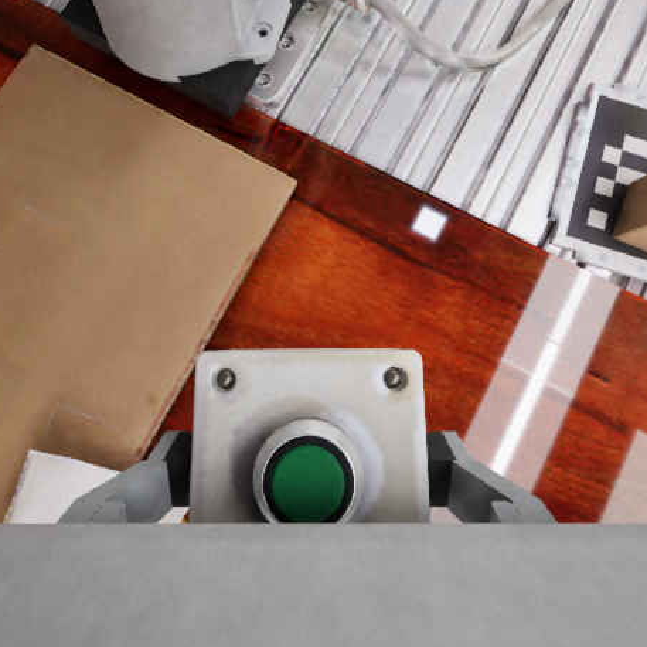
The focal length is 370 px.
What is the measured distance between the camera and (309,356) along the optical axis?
0.377 feet

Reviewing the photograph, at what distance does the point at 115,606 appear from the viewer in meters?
0.068

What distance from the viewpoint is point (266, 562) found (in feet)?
0.248

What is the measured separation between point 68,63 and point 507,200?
43.7 cm

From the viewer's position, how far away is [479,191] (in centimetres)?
34.8

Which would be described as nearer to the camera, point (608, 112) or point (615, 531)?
point (615, 531)

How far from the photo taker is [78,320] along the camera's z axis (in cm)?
31.9

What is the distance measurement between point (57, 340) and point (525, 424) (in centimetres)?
41.4

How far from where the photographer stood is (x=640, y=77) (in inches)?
14.16

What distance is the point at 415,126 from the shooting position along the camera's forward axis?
36.2 cm

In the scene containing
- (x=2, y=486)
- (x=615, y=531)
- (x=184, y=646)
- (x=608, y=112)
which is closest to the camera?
(x=184, y=646)

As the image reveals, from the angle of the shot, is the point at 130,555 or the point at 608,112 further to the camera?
the point at 608,112

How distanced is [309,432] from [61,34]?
18.64 inches

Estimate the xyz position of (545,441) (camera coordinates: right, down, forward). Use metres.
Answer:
(0.194, 0.099, 0.336)

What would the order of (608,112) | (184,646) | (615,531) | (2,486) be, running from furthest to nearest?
(608,112) > (2,486) > (615,531) > (184,646)

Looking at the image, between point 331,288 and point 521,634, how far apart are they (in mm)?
287

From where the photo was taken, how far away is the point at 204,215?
1.073 feet

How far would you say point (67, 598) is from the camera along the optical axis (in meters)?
0.069

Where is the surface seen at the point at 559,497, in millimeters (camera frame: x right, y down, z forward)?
(203, 146, 334)

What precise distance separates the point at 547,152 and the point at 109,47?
41.9cm

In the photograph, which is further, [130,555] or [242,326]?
[242,326]

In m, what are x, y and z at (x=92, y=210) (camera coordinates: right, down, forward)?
(-0.208, -0.105, 0.324)

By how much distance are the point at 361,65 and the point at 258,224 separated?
19.4cm
